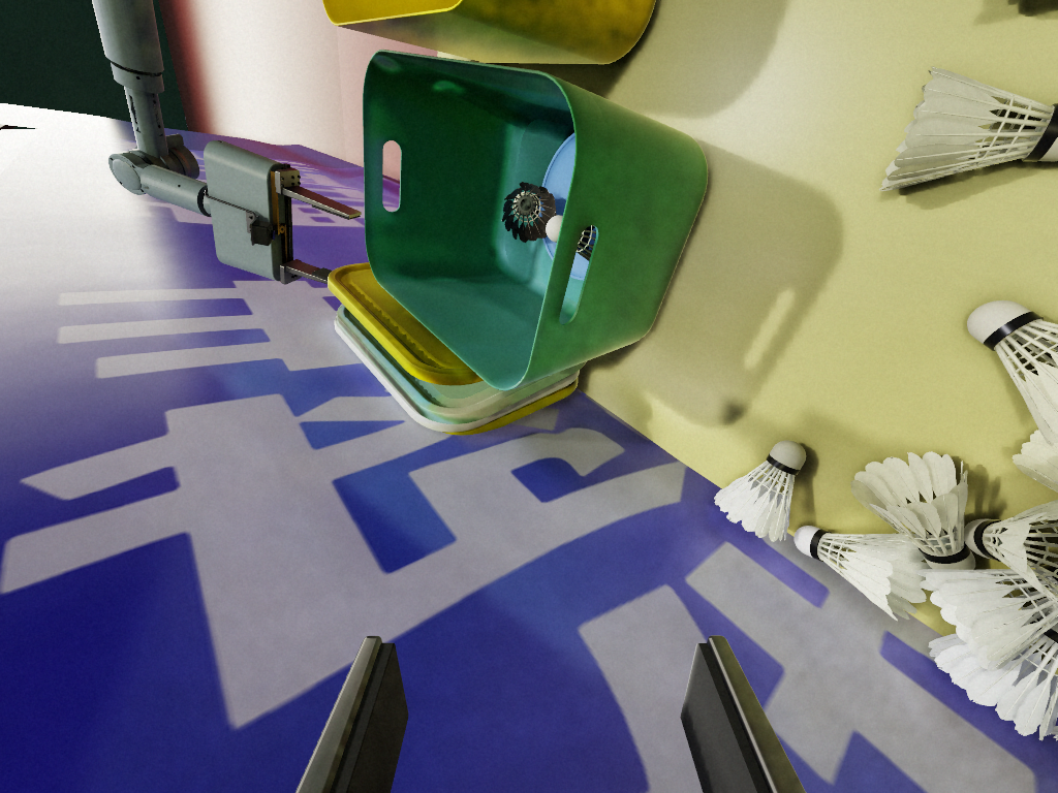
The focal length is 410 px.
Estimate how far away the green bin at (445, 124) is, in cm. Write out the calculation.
Real size ≈ 36.6 cm
Edge pixels: (363, 167), (667, 289)
Size in the image = √((667 - 363)² + (289 - 167)²) = 328 px
Depth = focal length · real size / size in the image = 410 · 36.6 / 328 = 45.8 cm
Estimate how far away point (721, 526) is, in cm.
39.3
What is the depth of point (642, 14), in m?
0.37
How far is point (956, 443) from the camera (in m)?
0.29
